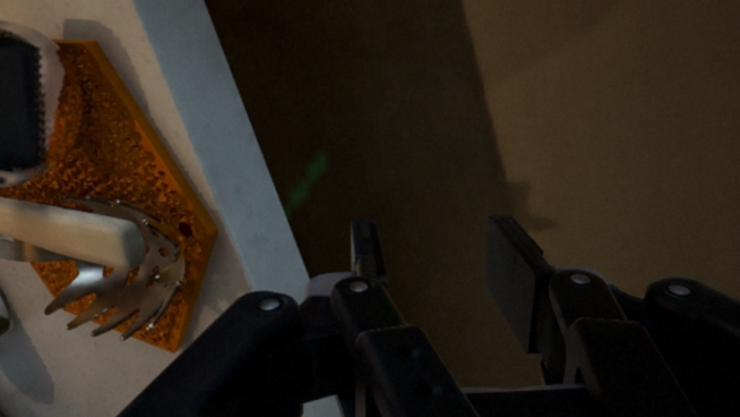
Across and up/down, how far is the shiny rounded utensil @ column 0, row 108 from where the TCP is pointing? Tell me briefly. Jog 15.5 centimetres left and 3.0 centimetres up.
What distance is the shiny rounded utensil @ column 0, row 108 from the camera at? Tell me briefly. Around 21.8 centimetres.
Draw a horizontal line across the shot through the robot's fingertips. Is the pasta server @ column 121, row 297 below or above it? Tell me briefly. The pasta server @ column 121, row 297 appears below the robot's fingertips in the shot.
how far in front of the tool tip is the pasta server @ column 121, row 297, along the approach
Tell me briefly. 9.0 centimetres more.
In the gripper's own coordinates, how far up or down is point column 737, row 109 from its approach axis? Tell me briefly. Shift 1.3 centimetres up.
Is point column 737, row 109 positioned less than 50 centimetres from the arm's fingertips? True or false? true
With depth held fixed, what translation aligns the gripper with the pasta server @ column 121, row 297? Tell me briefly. Just 12.7 centimetres left and 6.5 centimetres down.
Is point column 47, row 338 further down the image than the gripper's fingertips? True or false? True.
